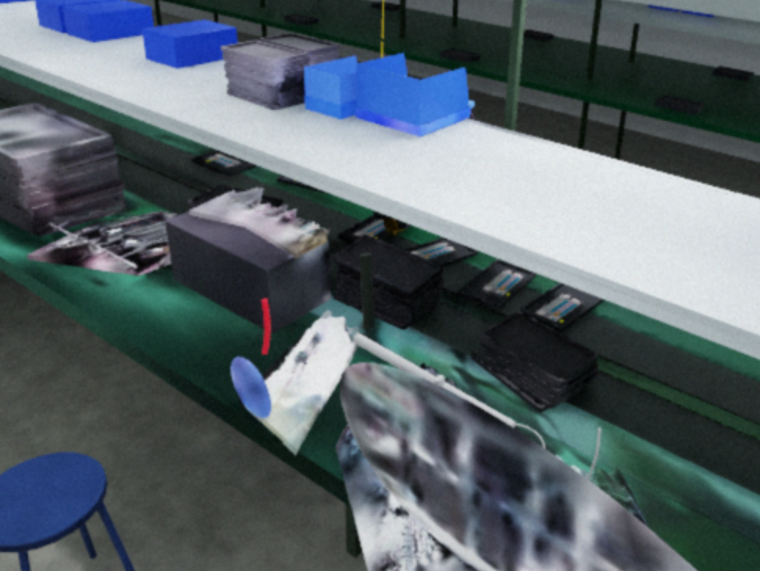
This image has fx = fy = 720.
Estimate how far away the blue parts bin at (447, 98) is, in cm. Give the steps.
Real span ≈ 37.2 cm
Edge pixels: (357, 83), (471, 109)
Span in pixels = √((471 − 357)² + (109 − 83)²) = 117 px
Distance = focal length × real span ÷ span in pixels = 720 × 37.2 ÷ 117 = 228.9 cm
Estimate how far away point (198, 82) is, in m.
2.542
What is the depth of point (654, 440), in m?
1.684
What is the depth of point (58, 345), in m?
3.068
